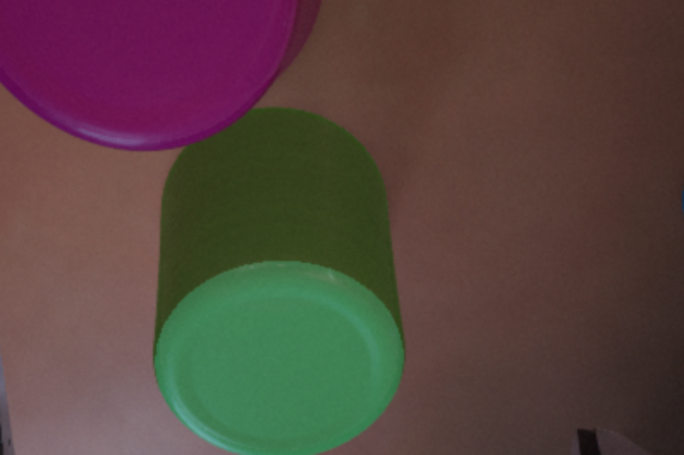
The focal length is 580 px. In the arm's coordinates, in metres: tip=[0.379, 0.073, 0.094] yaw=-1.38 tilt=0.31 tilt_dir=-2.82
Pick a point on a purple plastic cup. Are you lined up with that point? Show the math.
Purple plastic cup: at (98, 14)
Spot straight below the gripper: (286, 348)
Error right in the image ≈ -0.029 m
Error up in the image ≈ 0.066 m
Image right, in the arm's axes = (cos(yaw), sin(yaw)) = (cos(-1.38), sin(-1.38)) = (0.190, -0.982)
Image up, in the arm's axes = (-sin(yaw), cos(yaw)) = (0.982, 0.190)
Move = error right · image right + error up · image up = -0.029 · (0.190, -0.982) + 0.066 · (0.982, 0.190) = (0.059, 0.041) m
Goal = tip + move = (0.379, 0.073) + (0.059, 0.041) = (0.438, 0.114) m
Distance to move = √(0.059² + 0.041²) = 0.072 m
Lined up (within 0.02 m)? 0.072 ≥ 0.02, so no
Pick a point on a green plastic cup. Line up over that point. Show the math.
Green plastic cup: at (244, 321)
Spot straight below the gripper: (286, 348)
Error right in the image ≈ -0.009 m
Error up in the image ≈ 0.007 m
Image right, in the arm's axes = (cos(yaw), sin(yaw)) = (cos(-1.38), sin(-1.38)) = (0.190, -0.982)
Image up, in the arm's axes = (-sin(yaw), cos(yaw)) = (0.982, 0.190)
Move = error right · image right + error up · image up = -0.009 · (0.190, -0.982) + 0.007 · (0.982, 0.190) = (0.005, 0.010) m
Goal = tip + move = (0.379, 0.073) + (0.005, 0.010) = (0.384, 0.083) m
Distance to move = √(0.005² + 0.010²) = 0.011 m
Lined up before the move (within 0.02 m)? 0.011 < 0.02, so yes
